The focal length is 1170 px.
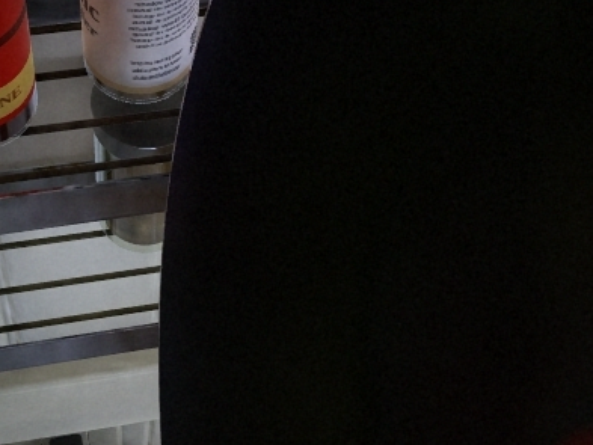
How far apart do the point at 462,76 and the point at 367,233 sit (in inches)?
2.16

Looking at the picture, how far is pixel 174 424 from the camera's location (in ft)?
1.02

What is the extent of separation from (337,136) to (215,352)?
2.75 inches

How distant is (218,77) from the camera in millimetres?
272

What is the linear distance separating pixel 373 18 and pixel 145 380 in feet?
1.69

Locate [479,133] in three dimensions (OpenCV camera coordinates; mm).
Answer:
(37, -18, 241)

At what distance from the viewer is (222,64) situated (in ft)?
0.88

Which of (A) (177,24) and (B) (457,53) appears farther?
(A) (177,24)

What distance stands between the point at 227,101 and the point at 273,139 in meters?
0.01

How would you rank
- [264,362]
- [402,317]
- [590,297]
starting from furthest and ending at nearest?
[264,362] > [402,317] > [590,297]

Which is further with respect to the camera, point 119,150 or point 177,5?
point 119,150

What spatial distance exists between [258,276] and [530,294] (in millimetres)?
91

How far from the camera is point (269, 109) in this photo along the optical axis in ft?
0.90

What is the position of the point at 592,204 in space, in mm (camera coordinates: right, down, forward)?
(52, -3, 209)

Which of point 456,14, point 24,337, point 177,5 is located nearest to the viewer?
point 456,14

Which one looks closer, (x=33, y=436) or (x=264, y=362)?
(x=264, y=362)

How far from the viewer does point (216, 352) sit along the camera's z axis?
0.31 m

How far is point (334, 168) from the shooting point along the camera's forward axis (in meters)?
0.28

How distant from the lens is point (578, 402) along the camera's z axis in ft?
0.71

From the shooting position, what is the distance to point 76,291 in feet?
2.10

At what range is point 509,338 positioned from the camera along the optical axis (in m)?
0.23

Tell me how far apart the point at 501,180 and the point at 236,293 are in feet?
0.30

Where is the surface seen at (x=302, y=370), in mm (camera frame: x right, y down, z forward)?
(2, 38, 304)
